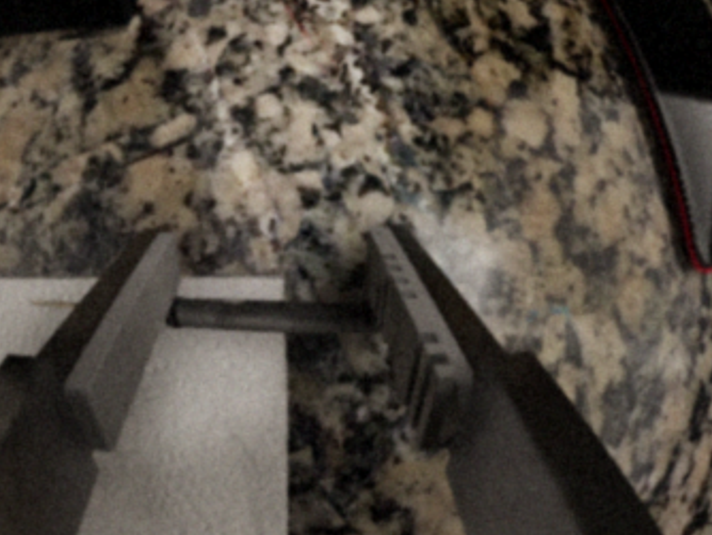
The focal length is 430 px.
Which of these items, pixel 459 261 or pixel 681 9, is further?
pixel 681 9

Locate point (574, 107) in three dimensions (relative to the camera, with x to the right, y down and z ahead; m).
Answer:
(0.062, -0.043, 0.103)

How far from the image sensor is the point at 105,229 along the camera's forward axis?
8.0 cm

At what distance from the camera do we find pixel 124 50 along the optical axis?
0.279 ft

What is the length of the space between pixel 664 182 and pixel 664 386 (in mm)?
59

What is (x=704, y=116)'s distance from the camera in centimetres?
10.5

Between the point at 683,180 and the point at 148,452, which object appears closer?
the point at 148,452

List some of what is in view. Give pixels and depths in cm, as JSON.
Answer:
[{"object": "small grey screwdriver", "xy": [357, 318], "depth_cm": 8.0}, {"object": "red-edged phone", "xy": [687, 86], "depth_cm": 10.6}]

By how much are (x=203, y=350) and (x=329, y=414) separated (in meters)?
0.028

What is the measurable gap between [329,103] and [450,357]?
0.067 m

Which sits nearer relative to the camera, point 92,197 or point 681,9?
point 92,197

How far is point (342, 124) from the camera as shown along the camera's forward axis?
9.1cm

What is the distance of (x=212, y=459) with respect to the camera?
0.077 metres

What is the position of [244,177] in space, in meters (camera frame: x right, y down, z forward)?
(-0.023, -0.019, 0.086)

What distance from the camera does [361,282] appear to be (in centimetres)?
8.8

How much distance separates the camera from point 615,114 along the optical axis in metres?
0.106

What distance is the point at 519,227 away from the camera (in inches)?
3.74

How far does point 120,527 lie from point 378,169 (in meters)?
0.098
